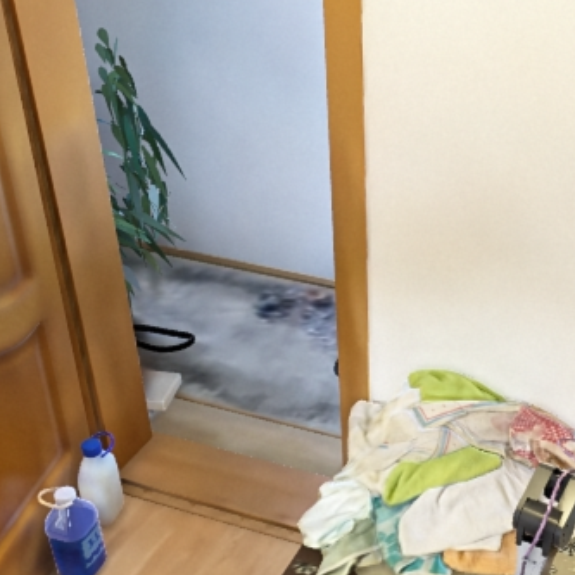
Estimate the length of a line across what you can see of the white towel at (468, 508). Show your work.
Real span ≈ 15.2 cm
Edges: (458, 483), (484, 550)
Apparent span = √((484 - 458)² + (550 - 483)²) = 72 px
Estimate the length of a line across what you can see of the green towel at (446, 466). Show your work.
Real span ≈ 25.3 cm
Edges: (383, 489), (488, 452)
Apparent span = √((488 - 383)² + (489 - 452)²) = 111 px
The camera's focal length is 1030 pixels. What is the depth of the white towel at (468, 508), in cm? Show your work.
Distance = focal length · real span / apparent span = 1030 · 15.2 / 72 = 217.4 cm
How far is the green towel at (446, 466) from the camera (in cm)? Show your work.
Distance = focal length · real span / apparent span = 1030 · 25.3 / 111 = 234.8 cm
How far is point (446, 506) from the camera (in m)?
2.216
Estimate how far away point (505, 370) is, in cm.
236.3
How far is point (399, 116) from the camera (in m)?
2.102
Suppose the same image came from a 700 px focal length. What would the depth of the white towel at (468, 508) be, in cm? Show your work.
Distance = focal length · real span / apparent span = 700 · 15.2 / 72 = 147.8 cm
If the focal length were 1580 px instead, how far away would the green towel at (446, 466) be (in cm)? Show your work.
Distance = focal length · real span / apparent span = 1580 · 25.3 / 111 = 360.1 cm
